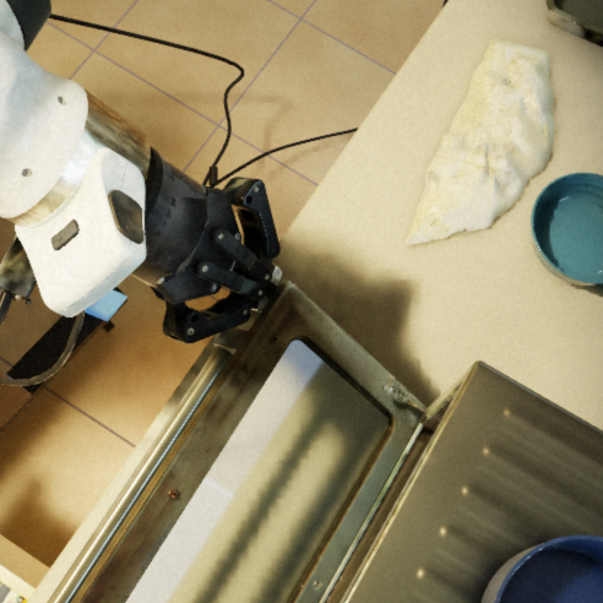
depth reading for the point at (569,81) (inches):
34
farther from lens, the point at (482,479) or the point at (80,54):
point at (80,54)
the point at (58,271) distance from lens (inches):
17
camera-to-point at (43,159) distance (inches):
17
